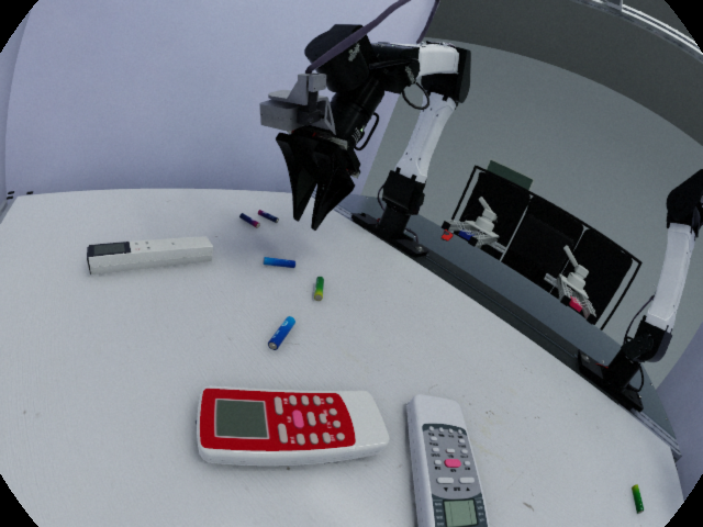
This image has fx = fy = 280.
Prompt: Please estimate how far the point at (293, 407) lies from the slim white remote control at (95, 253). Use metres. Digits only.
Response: 0.248

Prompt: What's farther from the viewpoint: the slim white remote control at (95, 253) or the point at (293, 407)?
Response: slim white remote control at (95, 253)

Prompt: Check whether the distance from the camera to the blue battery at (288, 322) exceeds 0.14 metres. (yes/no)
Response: yes

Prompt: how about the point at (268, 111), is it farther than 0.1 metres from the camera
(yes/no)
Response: yes

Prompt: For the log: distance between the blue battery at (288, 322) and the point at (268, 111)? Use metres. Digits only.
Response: 0.201

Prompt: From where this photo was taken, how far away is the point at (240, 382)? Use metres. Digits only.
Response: 0.189

